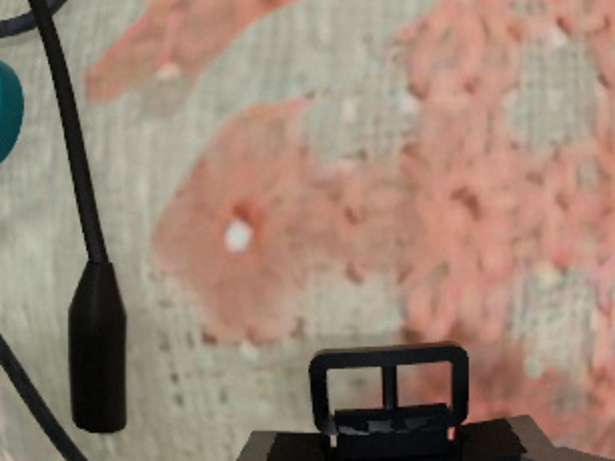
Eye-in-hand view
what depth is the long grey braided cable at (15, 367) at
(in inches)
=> 4.1 inches.
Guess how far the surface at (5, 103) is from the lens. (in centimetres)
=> 9.6 centimetres.
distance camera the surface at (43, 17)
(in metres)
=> 0.094 metres.
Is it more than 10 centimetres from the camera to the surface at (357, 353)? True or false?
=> False.
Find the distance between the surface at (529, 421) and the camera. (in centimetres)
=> 7.3 centimetres.
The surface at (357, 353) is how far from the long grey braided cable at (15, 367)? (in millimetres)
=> 93 millimetres.
